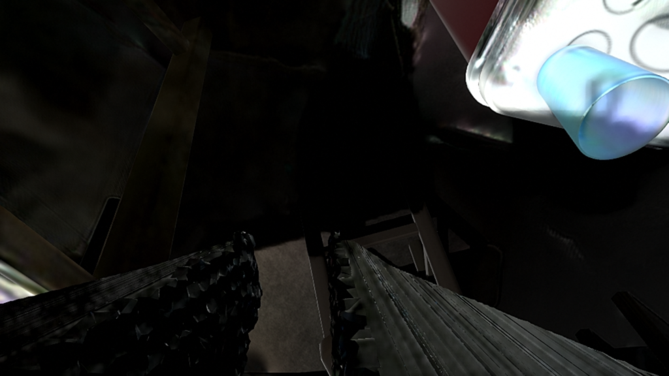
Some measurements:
Along the optical axis, what's the offset from the point at (x=228, y=290) to the light blue plastic cup @ (x=573, y=84) in millimeters? Just the number. 254
Along the optical axis, what's the offset from the point at (x=344, y=254) to the point at (x=527, y=6) in millimeters? Just the number. 290
Give the 3D distance separating the light blue plastic cup @ (x=573, y=84) and the point at (x=622, y=95). (in millimeters) Just the number. 64
Say the depth of the point at (x=622, y=95). (in millimeters) Just the number. 349
